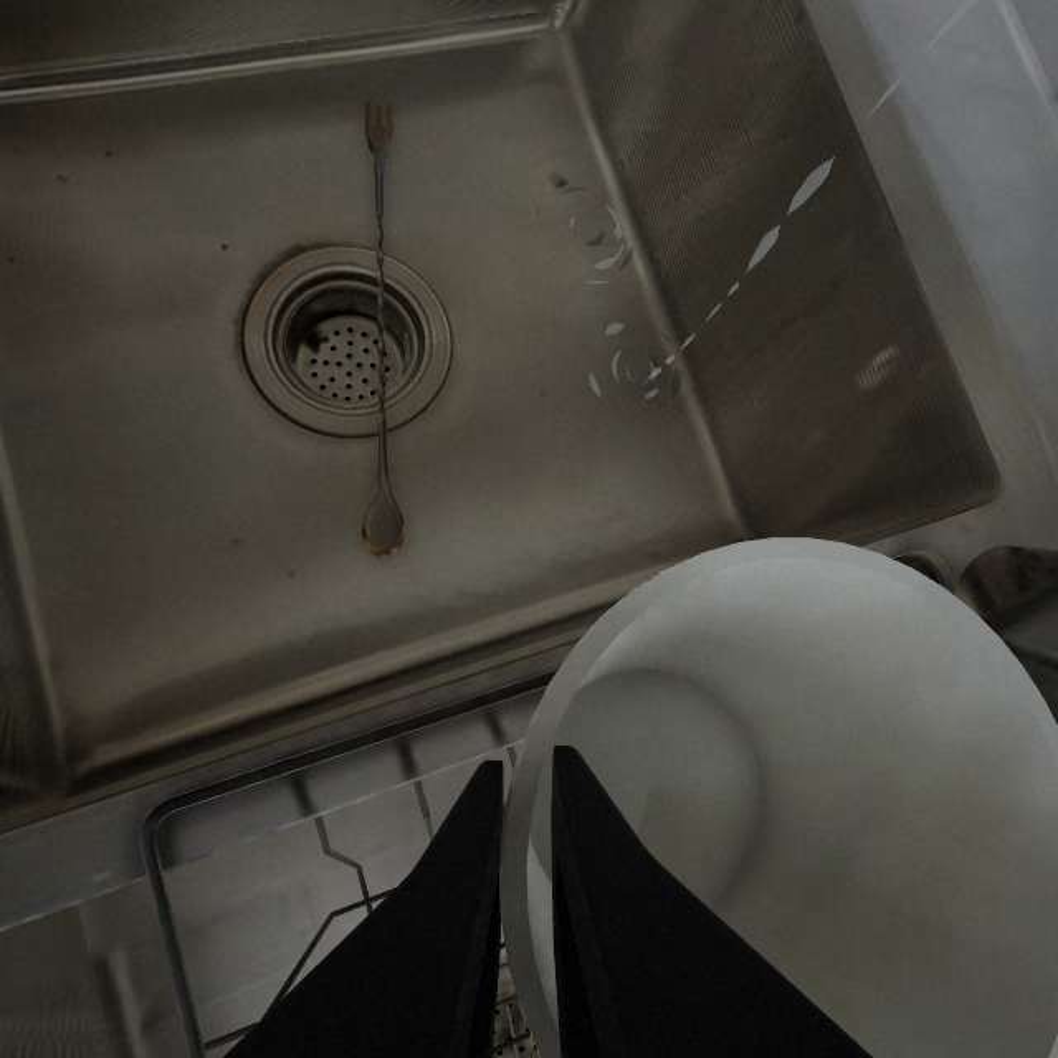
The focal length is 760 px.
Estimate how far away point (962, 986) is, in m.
0.124
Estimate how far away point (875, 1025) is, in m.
0.128
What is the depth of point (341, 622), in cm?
38.0
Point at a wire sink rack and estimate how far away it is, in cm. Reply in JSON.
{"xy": [162, 896], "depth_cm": 19.2}
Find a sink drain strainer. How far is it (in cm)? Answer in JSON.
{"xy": [354, 300], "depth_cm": 43.5}
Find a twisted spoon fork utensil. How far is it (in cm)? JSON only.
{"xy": [376, 531], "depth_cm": 39.0}
